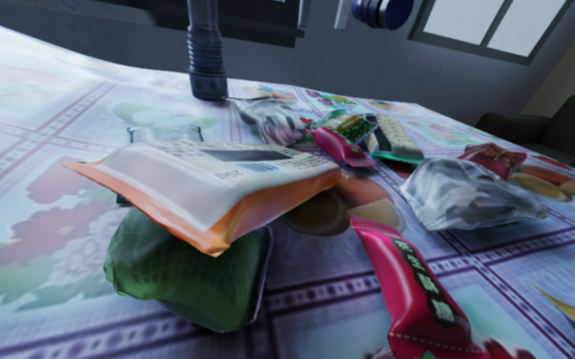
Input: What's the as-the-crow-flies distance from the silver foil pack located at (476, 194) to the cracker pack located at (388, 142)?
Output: 8.9 centimeters.
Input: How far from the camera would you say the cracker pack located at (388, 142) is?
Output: 20.0 centimeters.
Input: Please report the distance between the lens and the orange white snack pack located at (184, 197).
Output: 5.8 centimeters.
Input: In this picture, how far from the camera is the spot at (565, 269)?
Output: 11.7 centimeters.
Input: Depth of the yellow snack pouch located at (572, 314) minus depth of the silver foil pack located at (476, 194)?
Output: -4.8 centimeters.
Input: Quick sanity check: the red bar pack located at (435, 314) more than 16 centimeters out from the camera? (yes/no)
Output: No.
